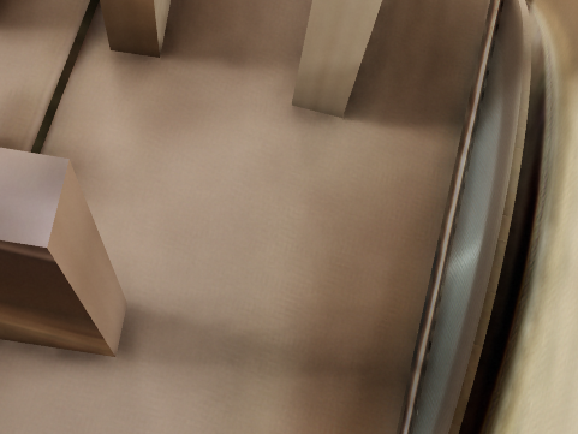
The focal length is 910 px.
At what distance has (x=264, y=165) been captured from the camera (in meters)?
0.286

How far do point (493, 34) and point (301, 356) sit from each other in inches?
5.15

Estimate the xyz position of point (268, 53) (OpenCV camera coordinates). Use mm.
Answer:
(-7, -54, 298)

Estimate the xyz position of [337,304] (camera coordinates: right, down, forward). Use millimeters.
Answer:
(15, 26, 274)

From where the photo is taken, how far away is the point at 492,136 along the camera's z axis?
26.8 cm

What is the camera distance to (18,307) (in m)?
0.209

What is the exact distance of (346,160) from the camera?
0.289m

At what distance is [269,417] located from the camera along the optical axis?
26.3cm

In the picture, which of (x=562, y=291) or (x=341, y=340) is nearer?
(x=562, y=291)

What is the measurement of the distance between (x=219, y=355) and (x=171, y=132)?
0.072m

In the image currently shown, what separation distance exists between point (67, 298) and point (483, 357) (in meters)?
0.123

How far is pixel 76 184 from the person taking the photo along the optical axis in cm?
16.6

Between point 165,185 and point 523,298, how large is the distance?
0.370ft

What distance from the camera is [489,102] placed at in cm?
28.6

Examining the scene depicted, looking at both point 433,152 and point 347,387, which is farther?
point 433,152

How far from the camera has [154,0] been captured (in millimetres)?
261
